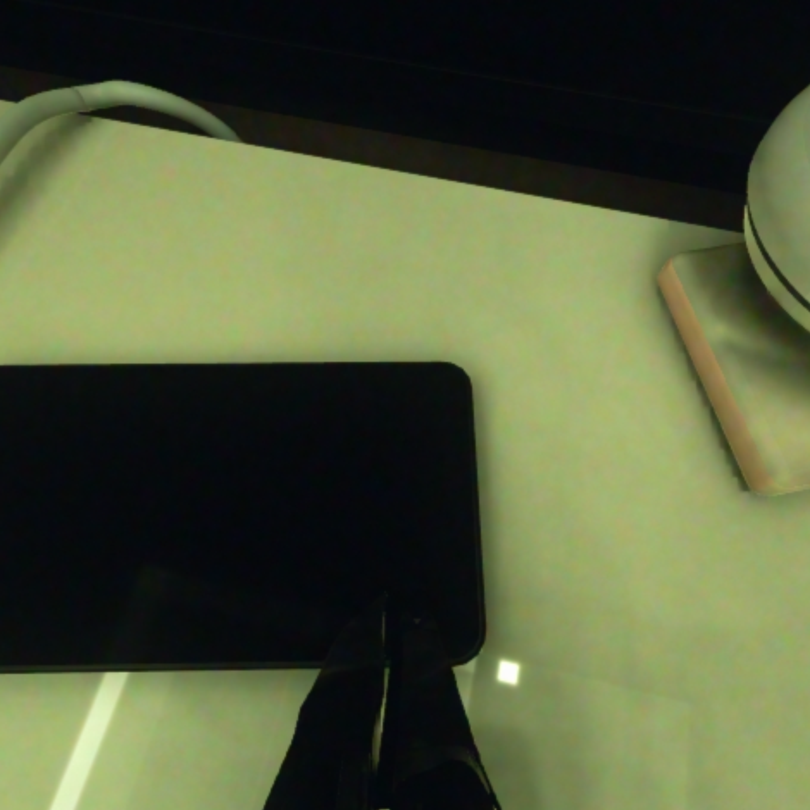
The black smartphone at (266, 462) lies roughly 6.3 centimetres from the fingertips.
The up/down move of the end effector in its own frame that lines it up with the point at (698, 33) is 12.8 centimetres up.
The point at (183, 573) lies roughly 6.4 centimetres from the fingertips.
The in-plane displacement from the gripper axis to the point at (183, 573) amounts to 5.6 centimetres left and 1.2 centimetres down.
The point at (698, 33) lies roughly 21.2 centimetres from the fingertips.
